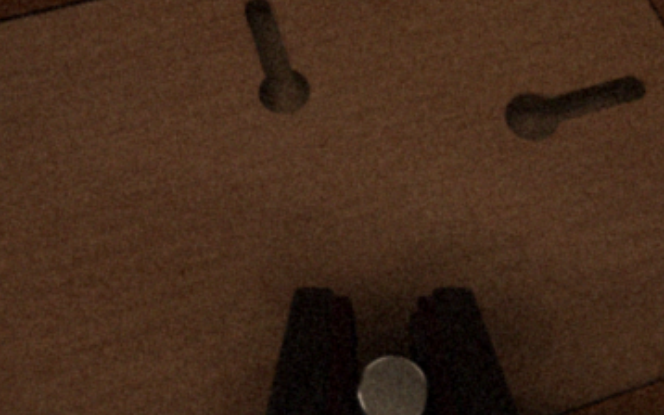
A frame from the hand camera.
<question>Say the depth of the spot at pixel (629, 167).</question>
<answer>It's roughly 108 millimetres from the lens.</answer>
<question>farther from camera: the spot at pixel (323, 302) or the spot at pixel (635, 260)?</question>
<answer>The spot at pixel (635, 260) is deeper.</answer>
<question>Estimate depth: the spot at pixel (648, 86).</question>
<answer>Its depth is about 114 millimetres.</answer>
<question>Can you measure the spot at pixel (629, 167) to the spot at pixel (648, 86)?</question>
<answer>That's roughly 19 millimetres.</answer>
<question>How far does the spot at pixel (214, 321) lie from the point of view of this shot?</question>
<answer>Roughly 102 millimetres from the viewpoint.</answer>
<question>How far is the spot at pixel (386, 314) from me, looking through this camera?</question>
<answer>Approximately 101 millimetres.</answer>
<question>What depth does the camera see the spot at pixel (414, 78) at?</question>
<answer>Estimated at 117 millimetres.</answer>
